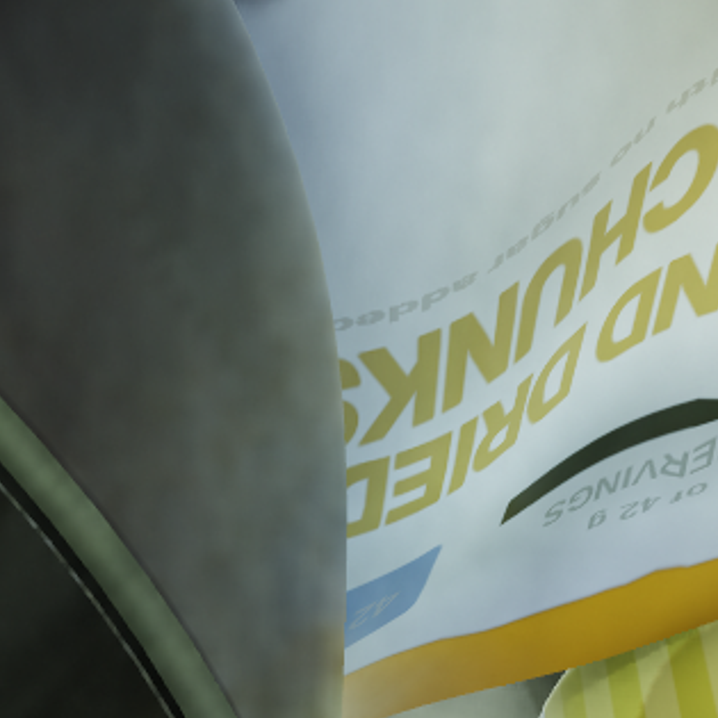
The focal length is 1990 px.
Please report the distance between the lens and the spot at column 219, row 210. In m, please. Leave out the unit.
0.11
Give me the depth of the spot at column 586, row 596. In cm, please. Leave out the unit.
24
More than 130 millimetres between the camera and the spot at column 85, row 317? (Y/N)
N.
